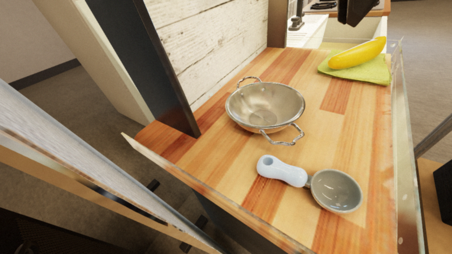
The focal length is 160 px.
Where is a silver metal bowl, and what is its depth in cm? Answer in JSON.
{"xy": [260, 102], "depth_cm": 24.1}
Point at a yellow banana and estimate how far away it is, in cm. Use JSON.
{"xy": [344, 58], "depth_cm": 25.0}
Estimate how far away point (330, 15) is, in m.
0.561
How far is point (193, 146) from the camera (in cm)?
20.4
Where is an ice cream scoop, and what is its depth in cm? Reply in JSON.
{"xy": [341, 188], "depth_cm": 13.6}
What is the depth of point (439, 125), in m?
0.431
